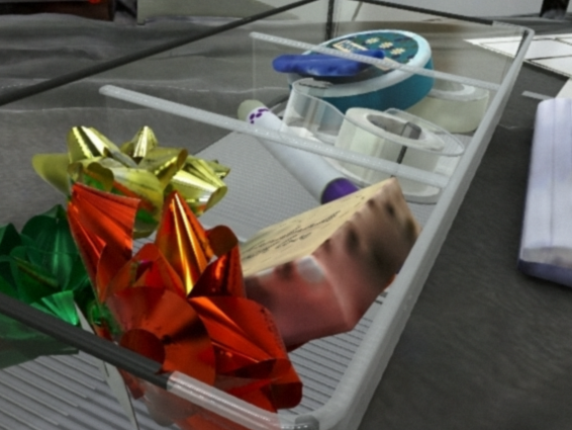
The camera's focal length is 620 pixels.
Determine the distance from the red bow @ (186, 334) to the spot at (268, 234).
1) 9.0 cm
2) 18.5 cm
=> 1
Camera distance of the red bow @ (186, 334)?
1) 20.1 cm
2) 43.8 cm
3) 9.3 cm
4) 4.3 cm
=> 3
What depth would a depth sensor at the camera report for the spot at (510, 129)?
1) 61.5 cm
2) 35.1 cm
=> 2
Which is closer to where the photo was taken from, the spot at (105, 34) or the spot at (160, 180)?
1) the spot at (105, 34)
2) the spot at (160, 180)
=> 2
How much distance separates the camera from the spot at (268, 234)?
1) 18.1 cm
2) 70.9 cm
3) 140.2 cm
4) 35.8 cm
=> 1
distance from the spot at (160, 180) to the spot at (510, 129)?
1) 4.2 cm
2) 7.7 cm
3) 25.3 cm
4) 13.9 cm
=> 3
